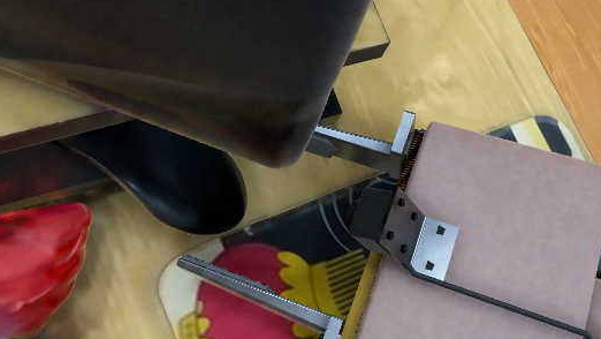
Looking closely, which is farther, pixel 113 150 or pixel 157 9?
pixel 113 150

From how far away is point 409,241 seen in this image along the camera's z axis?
278 millimetres

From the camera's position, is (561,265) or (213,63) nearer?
(213,63)

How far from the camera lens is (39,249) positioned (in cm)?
31.3

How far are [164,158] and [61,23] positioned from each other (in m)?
0.15

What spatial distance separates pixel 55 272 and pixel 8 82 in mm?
110

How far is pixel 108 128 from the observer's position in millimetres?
333

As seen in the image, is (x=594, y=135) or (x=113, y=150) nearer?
(x=113, y=150)

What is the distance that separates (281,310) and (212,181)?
85mm

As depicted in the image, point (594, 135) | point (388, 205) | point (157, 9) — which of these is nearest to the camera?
point (157, 9)

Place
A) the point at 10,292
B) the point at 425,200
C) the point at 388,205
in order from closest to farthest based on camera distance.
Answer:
the point at 388,205
the point at 425,200
the point at 10,292

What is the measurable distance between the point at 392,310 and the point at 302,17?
17.8cm

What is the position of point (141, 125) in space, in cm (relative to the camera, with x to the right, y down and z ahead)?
(-8.9, -2.5, 33.5)

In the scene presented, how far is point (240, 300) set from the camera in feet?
1.19

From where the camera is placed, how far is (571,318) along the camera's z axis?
26.5 cm

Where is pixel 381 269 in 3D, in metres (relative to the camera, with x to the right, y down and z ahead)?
(0.039, 0.048, 0.287)

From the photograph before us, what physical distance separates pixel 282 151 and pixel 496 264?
4.97 inches

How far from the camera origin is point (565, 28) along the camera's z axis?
1.33 metres

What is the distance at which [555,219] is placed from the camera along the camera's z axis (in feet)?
0.92

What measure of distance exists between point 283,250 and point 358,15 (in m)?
0.25

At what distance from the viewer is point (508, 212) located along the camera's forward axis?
0.29m

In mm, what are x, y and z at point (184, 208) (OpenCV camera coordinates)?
(-64, 21, 333)

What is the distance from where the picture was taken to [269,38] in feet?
0.50
